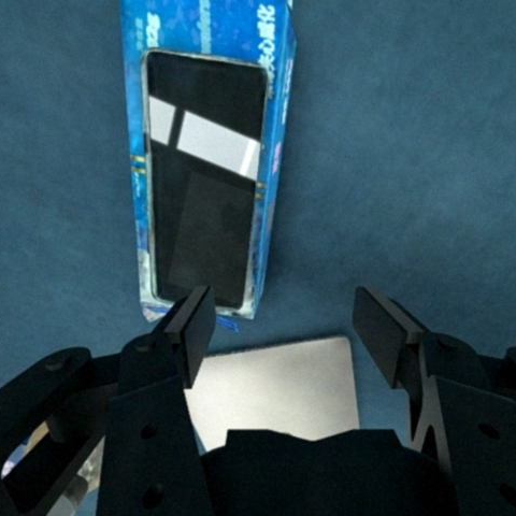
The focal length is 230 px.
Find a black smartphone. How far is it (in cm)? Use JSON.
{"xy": [205, 117], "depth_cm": 14.0}
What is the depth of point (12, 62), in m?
0.17
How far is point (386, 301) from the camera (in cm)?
8.8
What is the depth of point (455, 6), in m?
0.16
